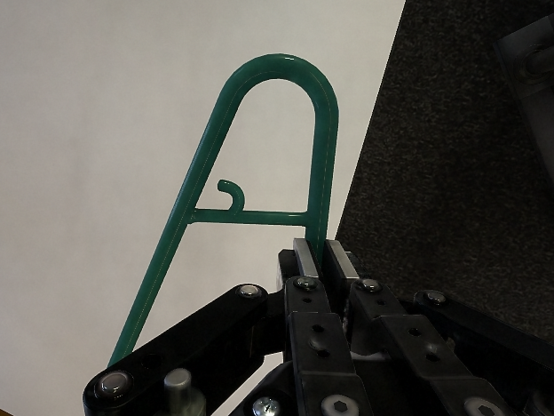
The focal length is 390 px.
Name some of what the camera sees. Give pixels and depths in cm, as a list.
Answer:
- green hanger [190, 187]: 15.0 cm

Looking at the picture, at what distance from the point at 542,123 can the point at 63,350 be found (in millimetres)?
1018

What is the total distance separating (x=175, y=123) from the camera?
1.295 feet

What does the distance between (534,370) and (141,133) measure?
0.390 metres

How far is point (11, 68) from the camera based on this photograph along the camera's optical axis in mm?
432

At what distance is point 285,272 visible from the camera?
0.141 meters

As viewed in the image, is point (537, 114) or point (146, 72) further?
point (537, 114)

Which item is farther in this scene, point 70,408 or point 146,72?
point 70,408

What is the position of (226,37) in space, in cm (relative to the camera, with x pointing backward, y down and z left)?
(-36.5, -15.7, 4.8)

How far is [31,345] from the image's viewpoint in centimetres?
51.5

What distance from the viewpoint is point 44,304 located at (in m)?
0.493

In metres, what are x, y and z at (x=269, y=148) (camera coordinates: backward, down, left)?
(-0.375, -0.056, 0.008)

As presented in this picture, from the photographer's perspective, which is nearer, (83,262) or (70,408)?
(83,262)

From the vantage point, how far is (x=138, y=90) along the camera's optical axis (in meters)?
0.398

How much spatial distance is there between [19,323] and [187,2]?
1.532 feet

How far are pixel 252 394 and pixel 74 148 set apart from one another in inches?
16.96

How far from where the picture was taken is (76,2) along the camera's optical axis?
39.6 cm

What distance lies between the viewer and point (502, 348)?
0.332 feet
